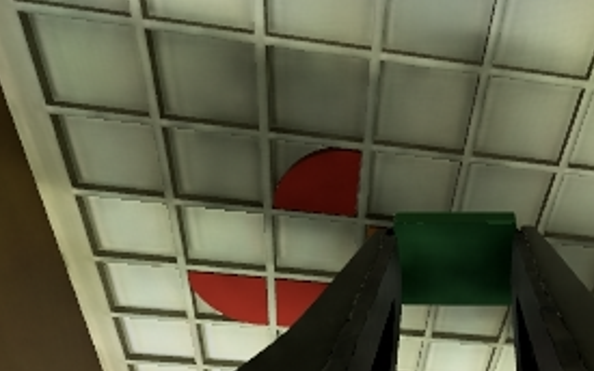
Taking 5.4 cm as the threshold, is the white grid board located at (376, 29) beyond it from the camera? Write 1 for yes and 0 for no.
1
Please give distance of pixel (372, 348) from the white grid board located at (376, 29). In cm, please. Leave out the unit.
7.1
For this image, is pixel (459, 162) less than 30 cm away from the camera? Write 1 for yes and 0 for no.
1
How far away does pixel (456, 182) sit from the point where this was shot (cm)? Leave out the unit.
13.2
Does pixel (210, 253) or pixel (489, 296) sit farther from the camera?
pixel (210, 253)
